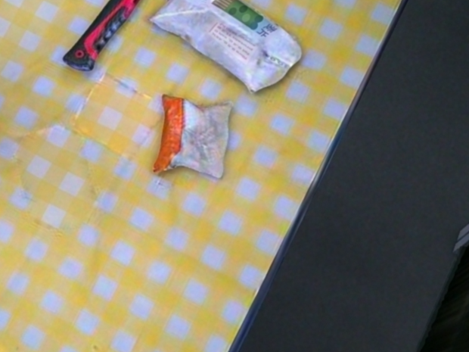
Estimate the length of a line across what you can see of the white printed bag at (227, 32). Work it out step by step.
Real span ≈ 10.1 cm
Endpoints: (210, 58), (248, 3)
Span in the image = √((248 − 210)² + (58 − 3)²) = 67 px
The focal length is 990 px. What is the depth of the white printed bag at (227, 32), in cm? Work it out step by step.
Distance = focal length × real span ÷ span in the image = 990 × 10.1 ÷ 67 = 149.2 cm
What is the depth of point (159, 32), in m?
1.460
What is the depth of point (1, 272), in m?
1.376
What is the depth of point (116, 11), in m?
1.450
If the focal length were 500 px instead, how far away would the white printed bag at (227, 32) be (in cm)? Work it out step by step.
Distance = focal length × real span ÷ span in the image = 500 × 10.1 ÷ 67 = 75.4 cm
